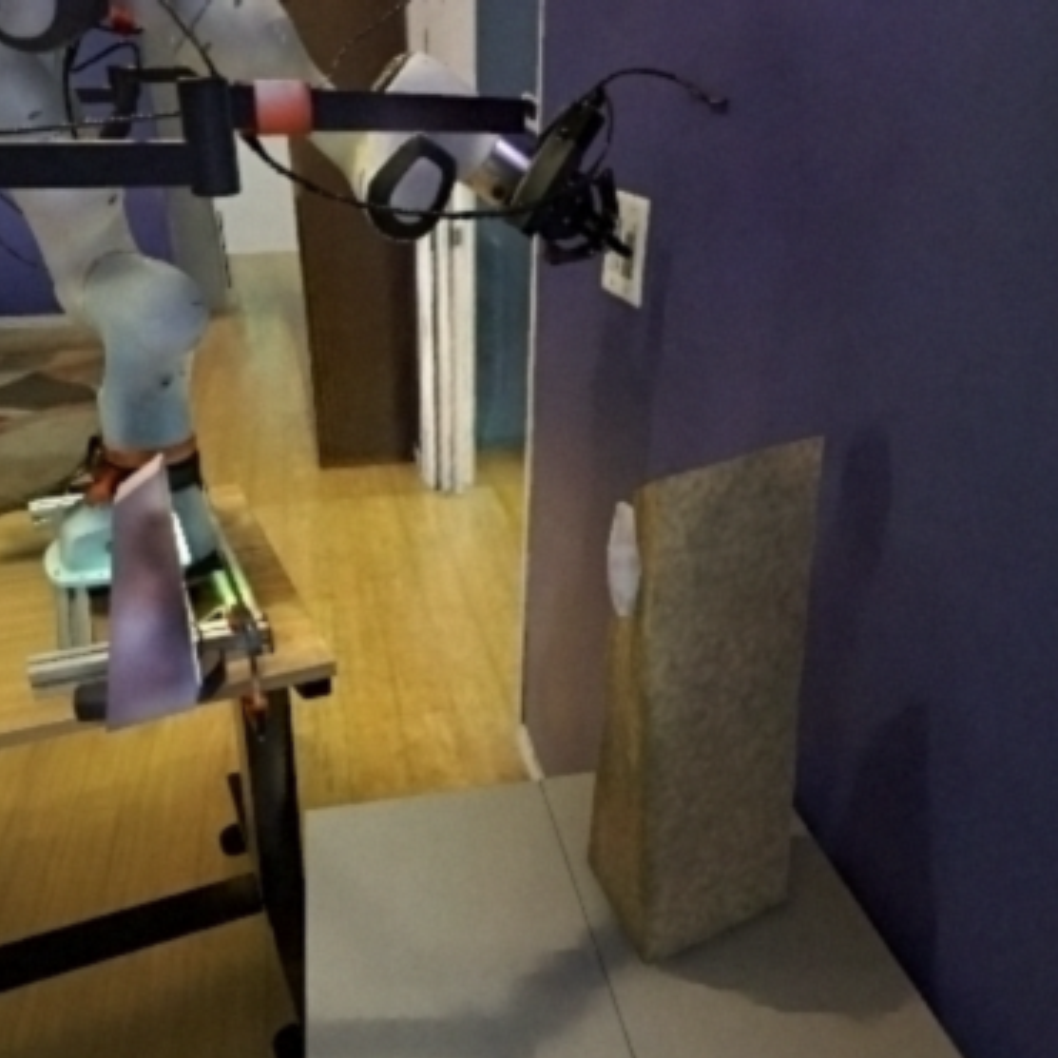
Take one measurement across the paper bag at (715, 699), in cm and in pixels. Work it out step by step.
Actual span: about 14.9 cm
Endpoints: (604, 690), (798, 706)
Apparent span = sqrt((798 - 604)^2 + (706 - 690)^2) = 195 px
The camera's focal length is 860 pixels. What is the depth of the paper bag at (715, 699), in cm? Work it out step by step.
Depth = focal length * actual span / apparent span = 860 * 14.9 / 195 = 65.7 cm
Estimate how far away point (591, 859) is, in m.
0.745
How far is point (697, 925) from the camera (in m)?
0.679
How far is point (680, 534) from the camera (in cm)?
54.9
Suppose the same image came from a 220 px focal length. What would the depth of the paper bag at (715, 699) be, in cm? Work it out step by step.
Depth = focal length * actual span / apparent span = 220 * 14.9 / 195 = 16.8 cm
